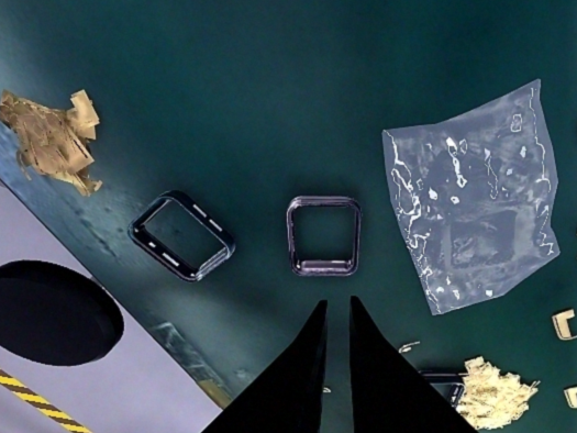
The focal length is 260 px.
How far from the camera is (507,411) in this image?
0.189m

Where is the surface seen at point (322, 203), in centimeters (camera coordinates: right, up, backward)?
(2.1, 0.7, -13.9)

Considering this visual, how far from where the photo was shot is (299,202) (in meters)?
0.140

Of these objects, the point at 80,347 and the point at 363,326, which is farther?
the point at 80,347

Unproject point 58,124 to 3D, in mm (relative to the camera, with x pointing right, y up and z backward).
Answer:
(-107, 44, -151)

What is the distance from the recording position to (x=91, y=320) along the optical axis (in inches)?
26.70

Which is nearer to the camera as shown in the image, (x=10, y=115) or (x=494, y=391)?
(x=10, y=115)

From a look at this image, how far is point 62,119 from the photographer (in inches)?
5.92

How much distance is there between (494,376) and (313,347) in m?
0.215

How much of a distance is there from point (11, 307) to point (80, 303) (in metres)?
0.152

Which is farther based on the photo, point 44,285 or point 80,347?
point 80,347

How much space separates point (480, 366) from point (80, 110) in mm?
309

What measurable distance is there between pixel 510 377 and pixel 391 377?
0.227 meters

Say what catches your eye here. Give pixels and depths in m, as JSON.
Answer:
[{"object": "clear bag", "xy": [499, 151], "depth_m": 0.117}]

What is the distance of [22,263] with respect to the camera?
679 mm

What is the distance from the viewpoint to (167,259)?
175mm

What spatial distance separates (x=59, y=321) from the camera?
693 mm

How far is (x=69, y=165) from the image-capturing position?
6.06 inches
